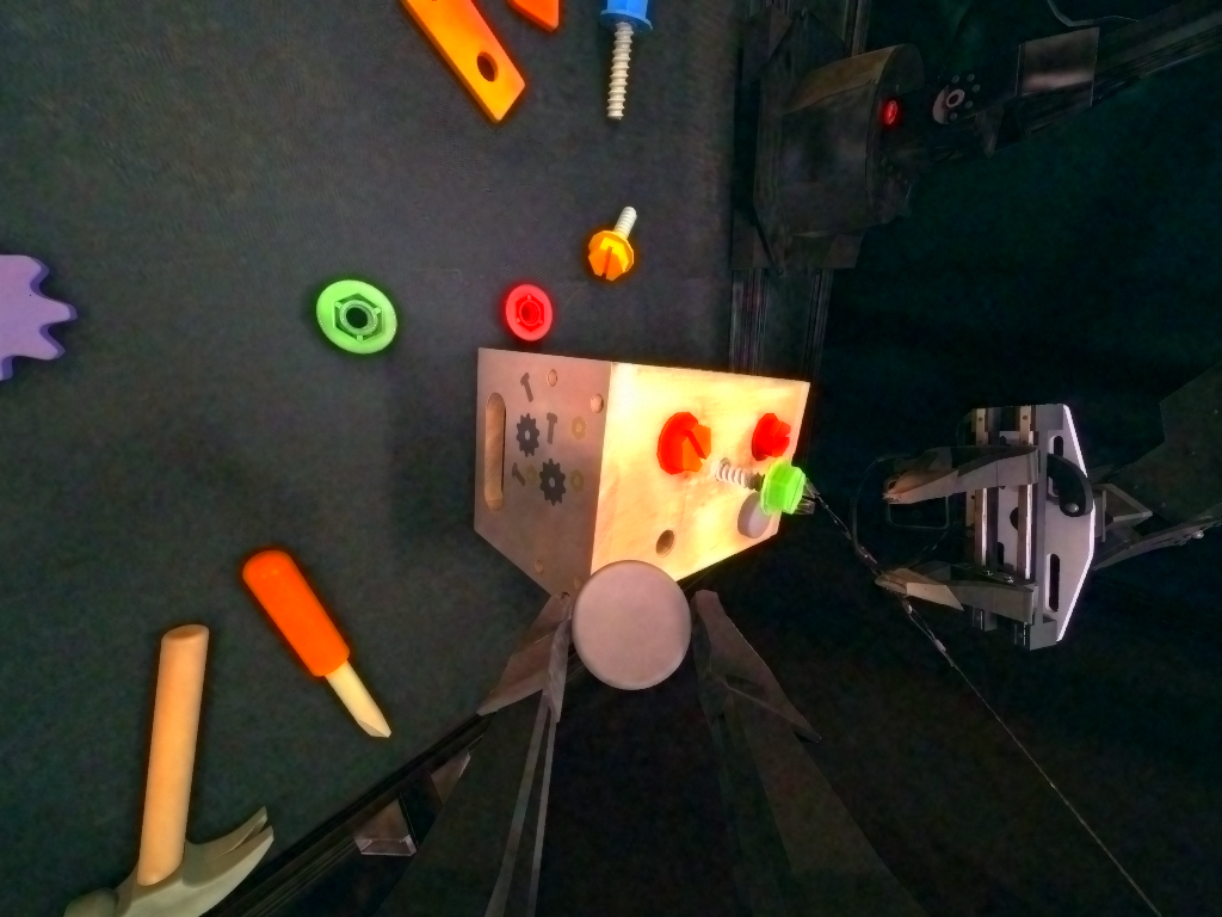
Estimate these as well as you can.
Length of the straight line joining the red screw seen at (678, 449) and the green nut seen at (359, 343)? 16.9cm
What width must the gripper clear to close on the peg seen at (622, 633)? 3.2cm
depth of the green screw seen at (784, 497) 21.1cm
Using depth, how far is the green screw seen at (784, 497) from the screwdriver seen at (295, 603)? 26.0cm
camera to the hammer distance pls 21.0cm
